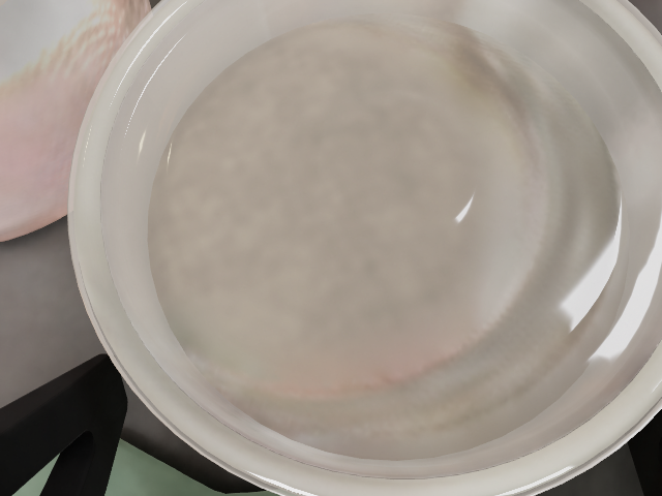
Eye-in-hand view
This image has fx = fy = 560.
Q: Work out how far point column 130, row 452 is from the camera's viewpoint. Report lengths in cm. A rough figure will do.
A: It's roughly 14 cm from the lens.
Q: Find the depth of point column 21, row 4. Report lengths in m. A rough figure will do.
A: About 0.10 m.
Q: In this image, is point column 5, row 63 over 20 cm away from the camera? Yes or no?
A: No.
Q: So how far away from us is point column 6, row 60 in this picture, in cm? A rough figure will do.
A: 11 cm.
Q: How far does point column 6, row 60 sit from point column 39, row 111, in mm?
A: Approximately 18 mm.
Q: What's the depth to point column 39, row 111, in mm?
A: About 123 mm from the camera.
